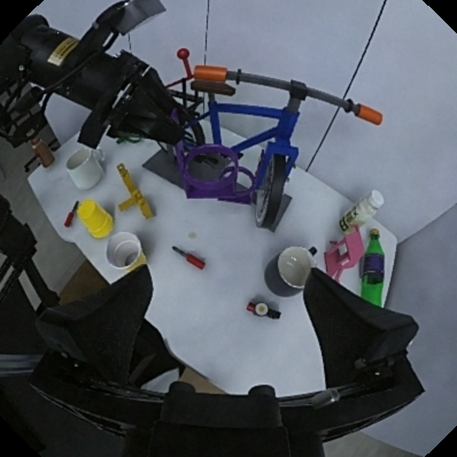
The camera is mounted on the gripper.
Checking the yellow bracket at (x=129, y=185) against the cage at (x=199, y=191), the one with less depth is the cage.
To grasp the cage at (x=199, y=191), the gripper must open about 3 inches.
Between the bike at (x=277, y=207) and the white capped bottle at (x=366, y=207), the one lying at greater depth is the white capped bottle.
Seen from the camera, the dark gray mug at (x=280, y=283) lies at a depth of 14 inches.
